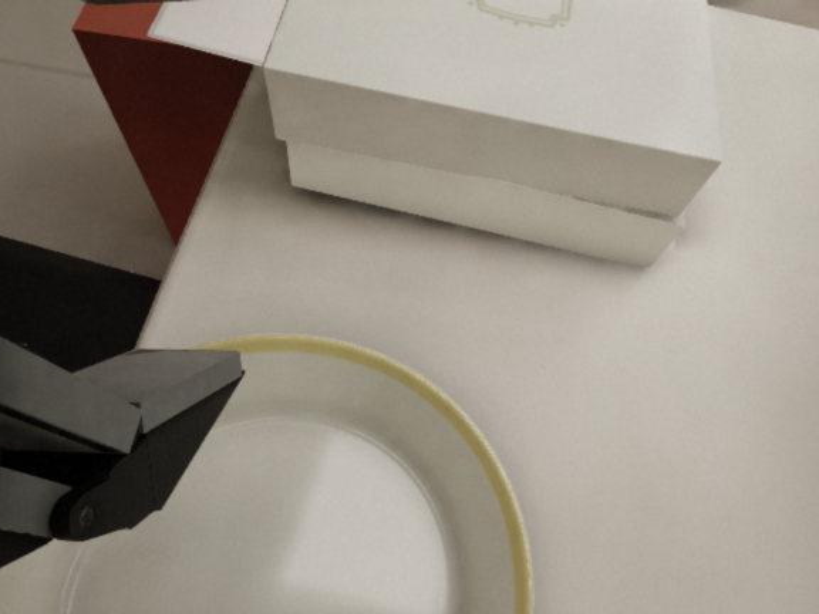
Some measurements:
The spot at pixel <114, 579> vs the spot at pixel <573, 390>, closer to tool tip? The spot at pixel <114, 579>.
how far to the white box near <542, 211> from the fingertips
Answer in centimeters. Round it. ~19 cm.
Fingertips: closer than 8 cm to the spot at pixel <310, 257>? Reply YES or NO. NO.
